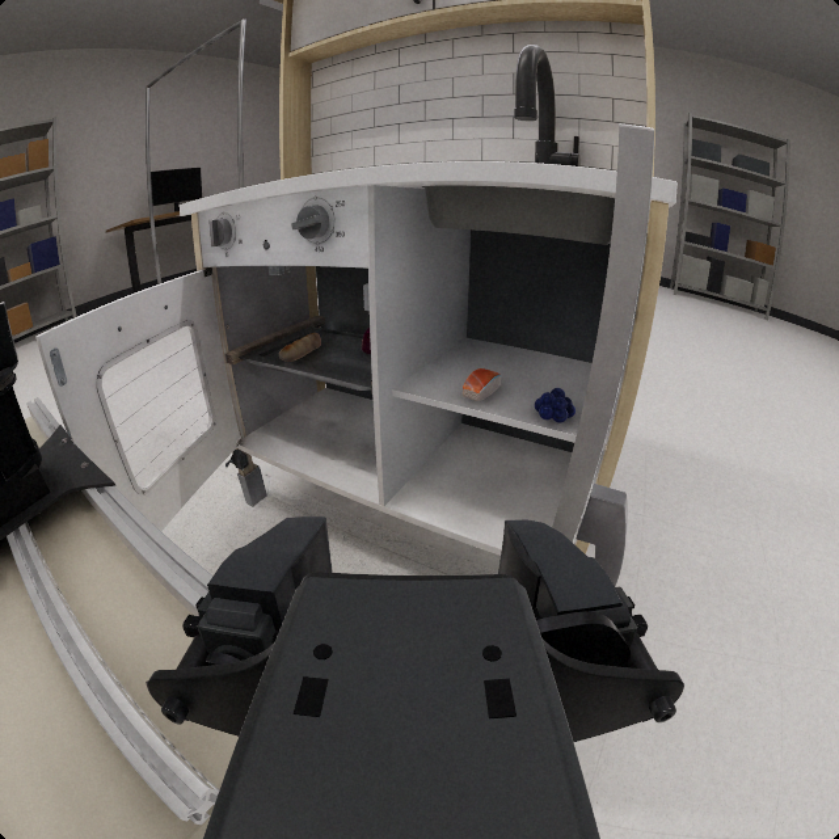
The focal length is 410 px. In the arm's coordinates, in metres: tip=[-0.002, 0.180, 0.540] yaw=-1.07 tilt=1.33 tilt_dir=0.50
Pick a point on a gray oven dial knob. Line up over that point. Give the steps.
Gray oven dial knob: pixel (308, 219)
Spot straight below the gripper: (416, 785)
Offset right in the image ≈ -0.118 m
Offset up in the image ≈ 0.362 m
Image right, in the arm's axes = (cos(yaw), sin(yaw)) = (cos(-1.07), sin(-1.07)) = (0.480, -0.877)
Image up, in the arm's axes = (-sin(yaw), cos(yaw)) = (0.877, 0.480)
Move = offset right × image right + offset up × image up = -0.118 × (0.480, -0.877) + 0.362 × (0.877, 0.480) = (0.261, 0.277) m
Goal = tip + move = (-0.002, 0.180) + (0.261, 0.277) = (0.259, 0.457) m
Distance to move = √(0.261² + 0.277²) = 0.381 m
Lined up before moving (within 0.02 m)? 0.381 ≥ 0.02, so no
